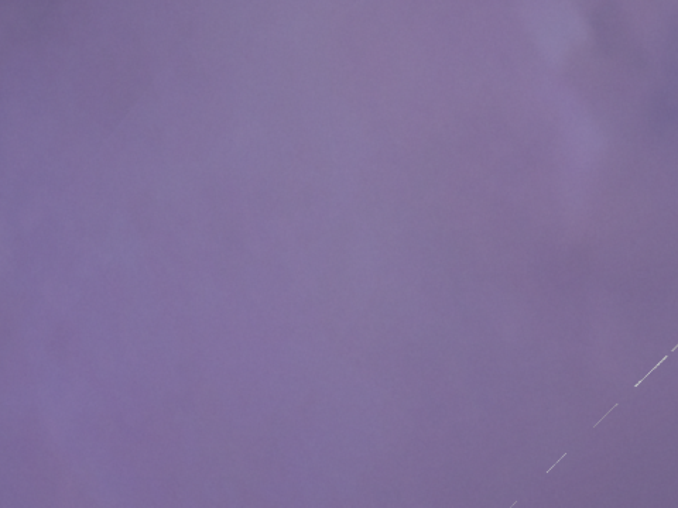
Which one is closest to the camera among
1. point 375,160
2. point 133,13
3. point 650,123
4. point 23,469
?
point 650,123

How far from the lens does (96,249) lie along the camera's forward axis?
95.8cm

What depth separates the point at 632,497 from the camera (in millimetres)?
826

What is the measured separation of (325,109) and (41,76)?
5.26 inches

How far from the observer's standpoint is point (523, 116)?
0.831 meters

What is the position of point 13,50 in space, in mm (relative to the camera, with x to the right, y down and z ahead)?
(-120, -75, 970)

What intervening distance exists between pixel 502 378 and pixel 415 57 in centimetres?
10.9

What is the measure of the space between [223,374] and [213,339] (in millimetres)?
13

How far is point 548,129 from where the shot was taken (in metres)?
0.826

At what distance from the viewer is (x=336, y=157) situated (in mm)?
881

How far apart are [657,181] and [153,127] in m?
0.209

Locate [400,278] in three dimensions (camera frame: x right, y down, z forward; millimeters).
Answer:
(20, 8, 871)

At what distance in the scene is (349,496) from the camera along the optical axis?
35.39 inches

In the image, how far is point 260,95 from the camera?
35.36 inches

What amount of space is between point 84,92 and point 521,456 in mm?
220

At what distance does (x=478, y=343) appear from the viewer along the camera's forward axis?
85.5cm

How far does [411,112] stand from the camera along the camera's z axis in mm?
859

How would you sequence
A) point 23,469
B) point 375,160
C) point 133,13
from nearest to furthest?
point 375,160, point 133,13, point 23,469

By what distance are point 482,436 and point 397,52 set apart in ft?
0.424

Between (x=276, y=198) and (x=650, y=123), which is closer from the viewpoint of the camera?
(x=650, y=123)

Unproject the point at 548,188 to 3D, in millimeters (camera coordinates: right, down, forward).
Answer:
(66, -21, 829)

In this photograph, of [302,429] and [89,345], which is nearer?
[302,429]

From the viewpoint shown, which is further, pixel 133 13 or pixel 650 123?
pixel 133 13
